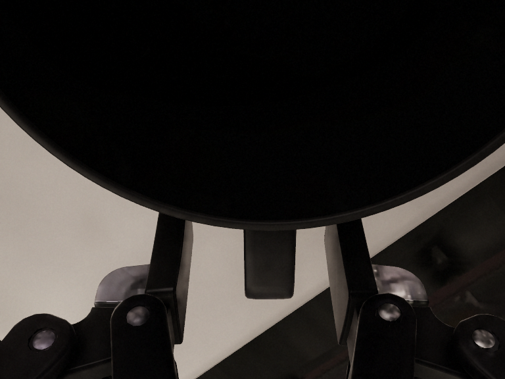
Prompt: How far ahead, along the approach direction, is the spot at (4, 148) from the gripper fingers?
[a] 1.1 in
[b] 1.9 in
Response: [b] 1.9 in

Prompt: How far away along the pointing direction is the spot at (329, 93) from the gripper fingertips?
[a] 3.0 in
[b] 1.4 in
Response: [b] 1.4 in

Prompt: How distant is the spot at (310, 66) from the gripper fingertips?
[a] 1.6 in
[b] 2.2 in
Response: [b] 2.2 in

Prompt: Relative to my gripper, is the spot at (329, 93) on the left or the right?
[a] right
[b] left
Response: [a] right

